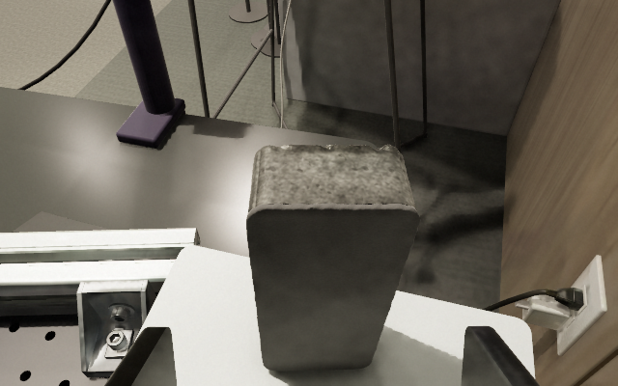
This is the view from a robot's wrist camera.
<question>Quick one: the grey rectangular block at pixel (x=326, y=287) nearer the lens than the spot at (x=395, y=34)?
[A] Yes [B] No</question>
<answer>A</answer>
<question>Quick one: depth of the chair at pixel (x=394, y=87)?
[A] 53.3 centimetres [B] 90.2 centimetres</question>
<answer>B</answer>
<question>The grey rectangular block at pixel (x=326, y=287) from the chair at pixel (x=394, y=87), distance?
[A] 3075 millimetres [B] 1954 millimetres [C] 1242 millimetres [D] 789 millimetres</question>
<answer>D</answer>
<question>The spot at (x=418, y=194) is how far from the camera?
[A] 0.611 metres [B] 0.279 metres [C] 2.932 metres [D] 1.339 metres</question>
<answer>D</answer>
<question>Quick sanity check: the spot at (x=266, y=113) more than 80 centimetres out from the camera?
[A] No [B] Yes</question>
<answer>B</answer>
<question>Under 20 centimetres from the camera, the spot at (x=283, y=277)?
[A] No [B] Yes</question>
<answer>B</answer>
